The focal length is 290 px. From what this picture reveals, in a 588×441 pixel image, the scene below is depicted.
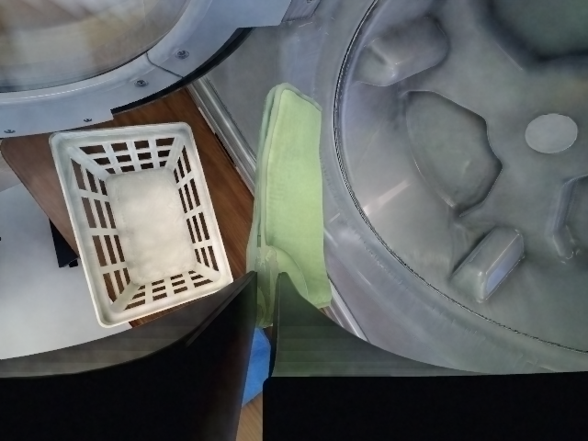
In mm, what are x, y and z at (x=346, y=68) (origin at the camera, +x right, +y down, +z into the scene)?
(35, -101, 189)

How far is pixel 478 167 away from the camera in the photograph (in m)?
0.25

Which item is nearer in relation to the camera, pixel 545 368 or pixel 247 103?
pixel 545 368

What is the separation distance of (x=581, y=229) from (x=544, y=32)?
143 mm

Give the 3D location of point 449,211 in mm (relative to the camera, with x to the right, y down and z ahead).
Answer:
(156, -9, 285)

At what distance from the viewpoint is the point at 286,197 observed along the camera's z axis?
12.7cm

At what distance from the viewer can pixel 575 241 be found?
222 millimetres

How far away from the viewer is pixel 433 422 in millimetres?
24

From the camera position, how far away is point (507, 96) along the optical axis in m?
0.19

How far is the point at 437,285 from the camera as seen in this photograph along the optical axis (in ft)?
0.80

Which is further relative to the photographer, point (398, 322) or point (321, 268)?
point (398, 322)

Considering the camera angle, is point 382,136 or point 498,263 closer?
point 498,263

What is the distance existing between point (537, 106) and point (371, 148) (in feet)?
0.38

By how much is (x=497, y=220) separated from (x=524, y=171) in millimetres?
51

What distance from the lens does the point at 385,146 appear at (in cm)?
26.7

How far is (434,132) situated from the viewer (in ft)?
0.87

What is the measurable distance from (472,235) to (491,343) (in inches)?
3.88

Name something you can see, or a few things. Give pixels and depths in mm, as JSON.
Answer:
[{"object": "green cloth", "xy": [284, 152], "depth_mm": 126}, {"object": "white basket", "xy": [152, 256], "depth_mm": 280}]
